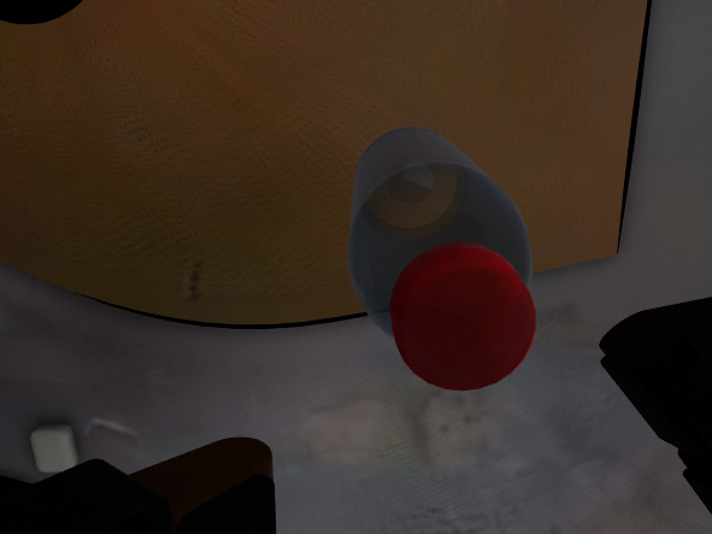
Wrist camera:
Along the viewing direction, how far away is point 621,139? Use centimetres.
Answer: 37.0 centimetres
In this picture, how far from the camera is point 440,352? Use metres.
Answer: 0.167 metres
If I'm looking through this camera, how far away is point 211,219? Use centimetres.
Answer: 38.8 centimetres
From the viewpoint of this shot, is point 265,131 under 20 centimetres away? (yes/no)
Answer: no
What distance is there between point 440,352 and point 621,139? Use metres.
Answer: 0.263 metres
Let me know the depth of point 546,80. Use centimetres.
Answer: 36.1 centimetres
